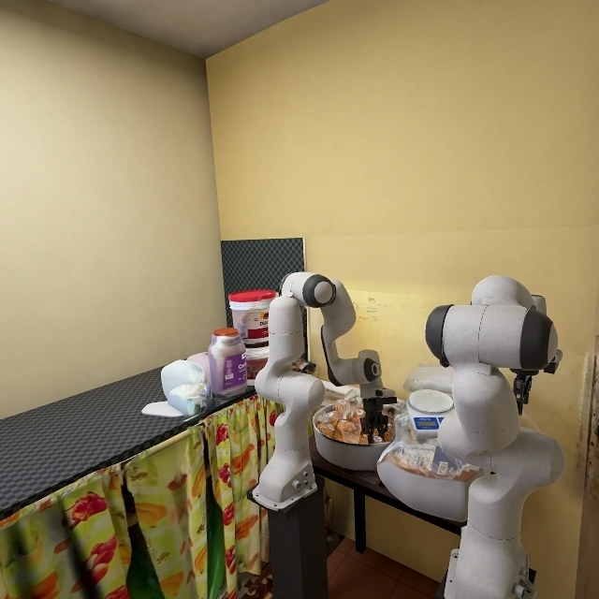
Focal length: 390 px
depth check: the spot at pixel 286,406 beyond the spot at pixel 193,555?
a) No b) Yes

a) No

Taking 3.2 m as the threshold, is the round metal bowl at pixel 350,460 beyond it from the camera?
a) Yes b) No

b) No

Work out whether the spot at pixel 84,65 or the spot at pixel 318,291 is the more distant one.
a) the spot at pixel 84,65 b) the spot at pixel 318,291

a) the spot at pixel 84,65

